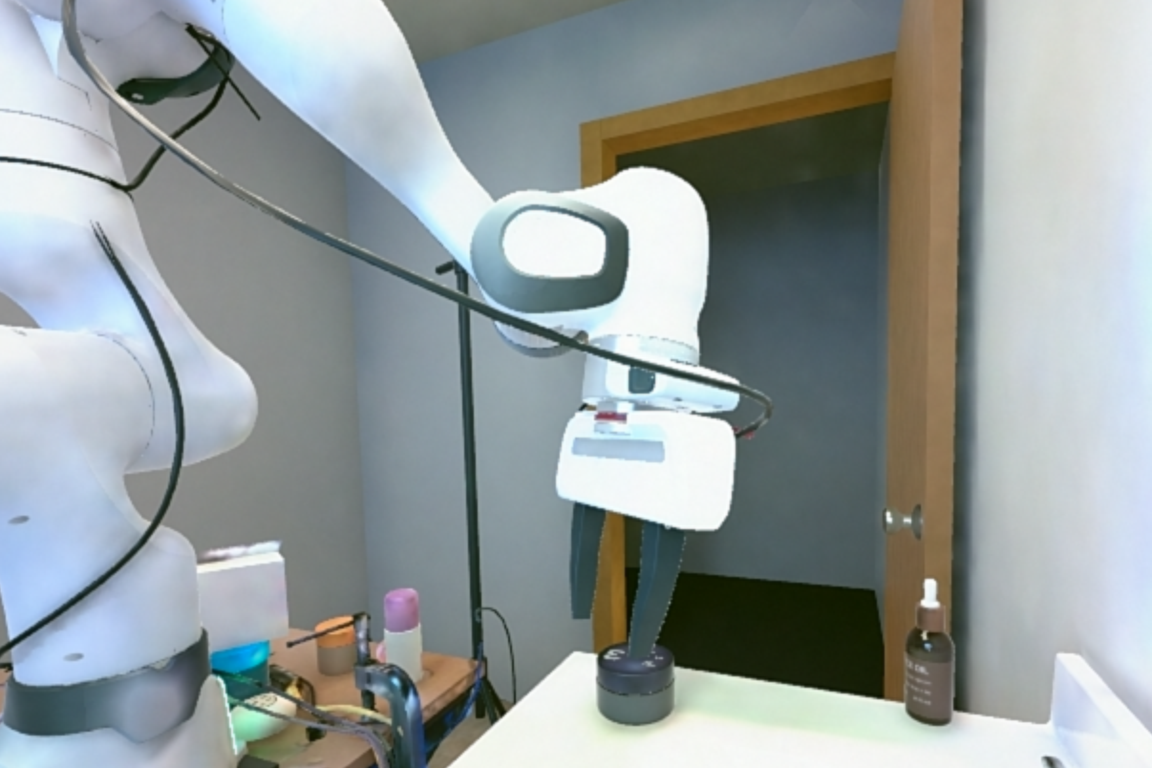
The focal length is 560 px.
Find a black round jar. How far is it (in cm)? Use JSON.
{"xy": [633, 715], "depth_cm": 48.9}
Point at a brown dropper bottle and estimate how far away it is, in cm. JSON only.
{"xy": [923, 677], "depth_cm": 48.0}
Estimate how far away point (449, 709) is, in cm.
65.2
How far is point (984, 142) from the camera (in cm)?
79.9
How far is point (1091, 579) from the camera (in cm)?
44.9
